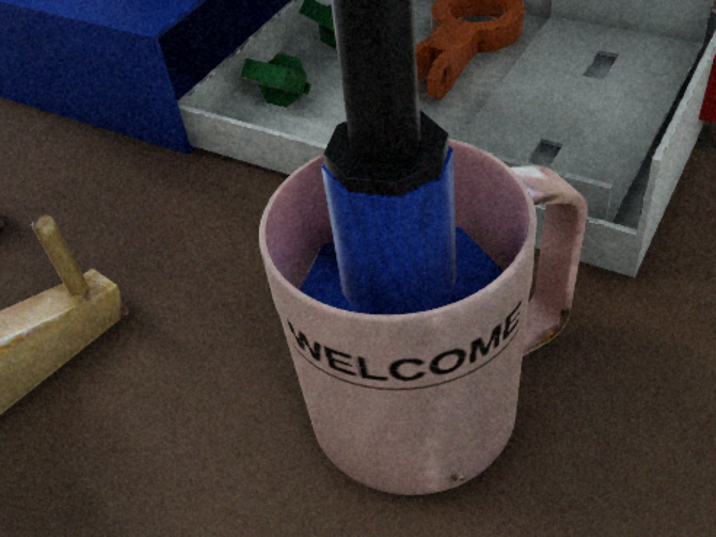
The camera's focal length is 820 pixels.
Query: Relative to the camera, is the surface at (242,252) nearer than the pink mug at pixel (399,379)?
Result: nope
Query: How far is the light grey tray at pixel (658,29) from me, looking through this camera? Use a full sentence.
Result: The estimated depth of the light grey tray at pixel (658,29) from the camera is 44.9 cm.
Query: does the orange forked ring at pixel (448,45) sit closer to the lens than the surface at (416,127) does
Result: nope
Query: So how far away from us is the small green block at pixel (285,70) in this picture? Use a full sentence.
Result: The scene depth at the small green block at pixel (285,70) is 42.4 cm.
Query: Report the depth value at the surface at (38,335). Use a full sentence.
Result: From the look of it, the surface at (38,335) is 32.4 cm from the camera.
